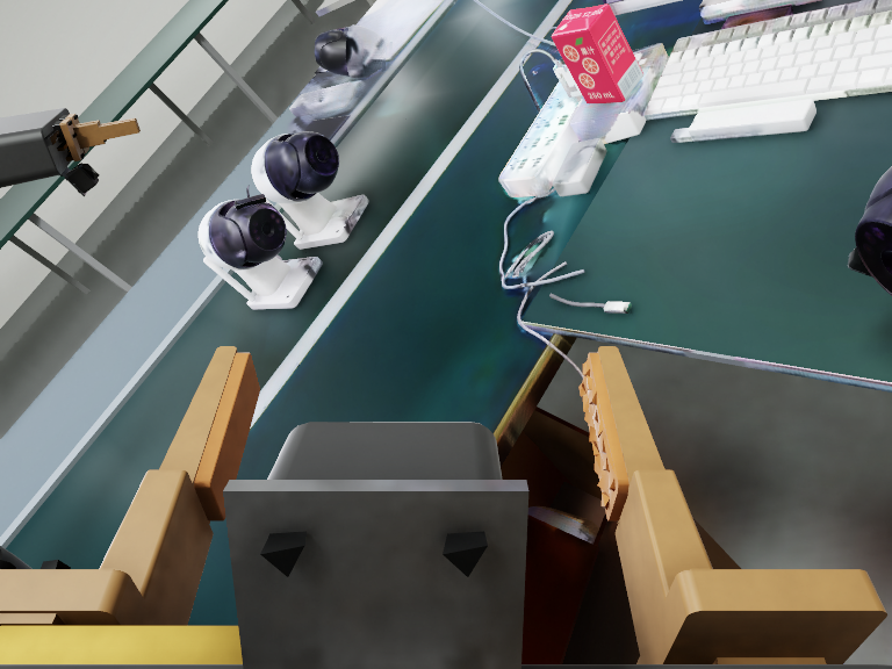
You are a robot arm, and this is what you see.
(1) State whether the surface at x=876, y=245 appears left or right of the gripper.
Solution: right
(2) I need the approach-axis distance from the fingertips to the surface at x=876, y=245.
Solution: 24.3 centimetres
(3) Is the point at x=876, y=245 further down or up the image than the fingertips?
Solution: up
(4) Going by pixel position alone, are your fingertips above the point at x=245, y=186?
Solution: no
